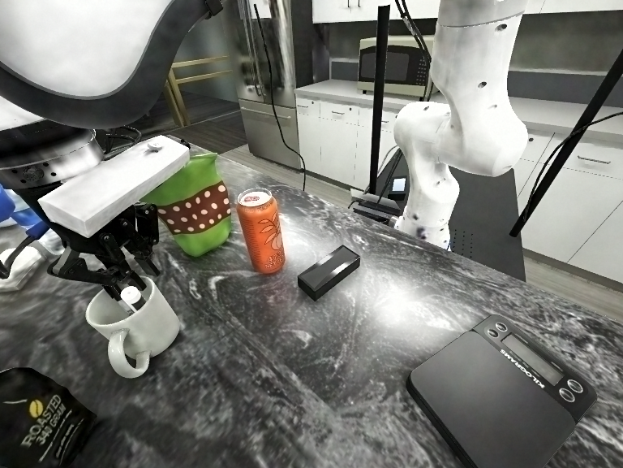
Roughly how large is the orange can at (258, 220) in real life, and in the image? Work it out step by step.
Physical size ≈ 15.7 cm
Opposite edges: (252, 188), (269, 272)
Size in the image = sqrt((269 - 252)^2 + (272 - 188)^2) = 86 px
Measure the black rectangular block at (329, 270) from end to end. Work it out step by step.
Physical size ≈ 12.1 cm
Opposite edges: (303, 291), (353, 251)
Size in the image = sqrt((353 - 303)^2 + (291 - 251)^2) = 64 px
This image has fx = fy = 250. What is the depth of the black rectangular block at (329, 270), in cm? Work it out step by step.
Depth = focal length * physical size / size in the image = 250 * 12.1 / 64 = 47.3 cm
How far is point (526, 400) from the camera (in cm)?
28.5
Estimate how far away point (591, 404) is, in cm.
29.1
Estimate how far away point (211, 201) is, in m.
0.504
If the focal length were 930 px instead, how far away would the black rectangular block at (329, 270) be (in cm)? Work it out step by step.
Depth = focal length * physical size / size in the image = 930 * 12.1 / 64 = 175.8 cm
